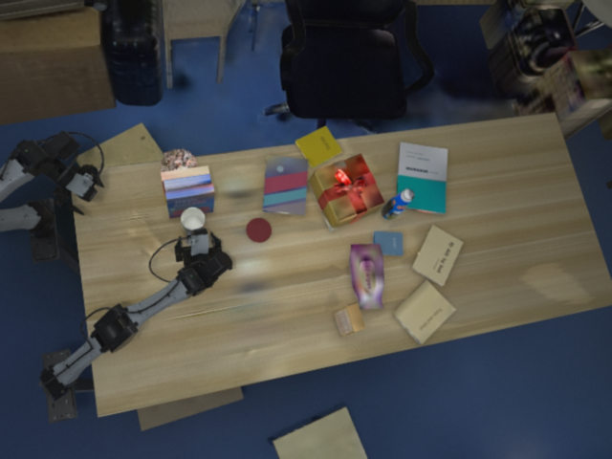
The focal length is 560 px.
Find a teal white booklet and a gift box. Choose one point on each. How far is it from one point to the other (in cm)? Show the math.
Teal white booklet: pixel (423, 176), depth ≈ 213.4 cm
Gift box: pixel (336, 188), depth ≈ 192.3 cm
Gap in the image plane ≈ 34.7 cm
Depth gap = 213.4 - 192.3 = 21.1 cm
Total distance = √(gap in the image plane² + depth gap²) = √(34.7² + 21.1²) = 40.6 cm
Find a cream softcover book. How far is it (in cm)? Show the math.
Pixel: (424, 302)
Opposite edges: (405, 329), (441, 294)
Size in the image = √((441 - 405)² + (329 - 294)²) = 50 px
True size ≈ 18.5 cm
Distance from the camera = focal length · true size / size in the image = 560 · 18.5 / 50 = 207.2 cm
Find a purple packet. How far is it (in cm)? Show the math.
Pixel: (365, 284)
Opposite edges: (365, 243), (368, 308)
Size in the image = √((368 - 365)² + (308 - 243)²) = 65 px
True size ≈ 22.7 cm
Distance from the camera = focal length · true size / size in the image = 560 · 22.7 / 65 = 195.6 cm
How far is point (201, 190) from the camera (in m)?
1.764
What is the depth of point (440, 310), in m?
1.996
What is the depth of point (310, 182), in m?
2.028
